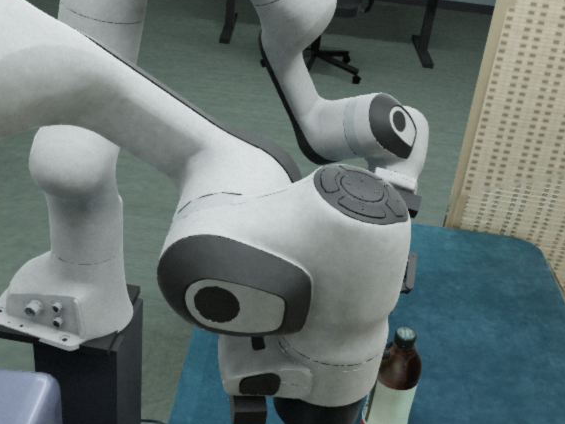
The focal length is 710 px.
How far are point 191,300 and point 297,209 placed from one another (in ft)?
0.319

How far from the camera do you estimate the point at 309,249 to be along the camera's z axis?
1.574ft

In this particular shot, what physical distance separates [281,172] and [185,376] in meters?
0.637

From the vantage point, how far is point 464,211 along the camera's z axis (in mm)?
1584

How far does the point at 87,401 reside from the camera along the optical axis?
4.007ft

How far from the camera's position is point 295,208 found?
0.482 meters

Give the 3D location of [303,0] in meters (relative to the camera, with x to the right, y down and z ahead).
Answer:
(0.027, -0.275, 0.917)

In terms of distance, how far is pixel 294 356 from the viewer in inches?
21.27

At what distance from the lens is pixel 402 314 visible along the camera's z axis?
1.314 m

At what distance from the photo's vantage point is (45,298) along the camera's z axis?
1129 mm

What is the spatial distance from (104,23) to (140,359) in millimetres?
674

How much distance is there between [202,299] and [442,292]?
3.188ft

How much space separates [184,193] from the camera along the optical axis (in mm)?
559

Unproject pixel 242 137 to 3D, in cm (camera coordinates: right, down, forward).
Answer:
(-3.3, -6.2, 58.5)

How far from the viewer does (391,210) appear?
1.581 feet

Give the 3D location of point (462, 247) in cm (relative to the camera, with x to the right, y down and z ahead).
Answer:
(39.0, 7.6, 153.5)
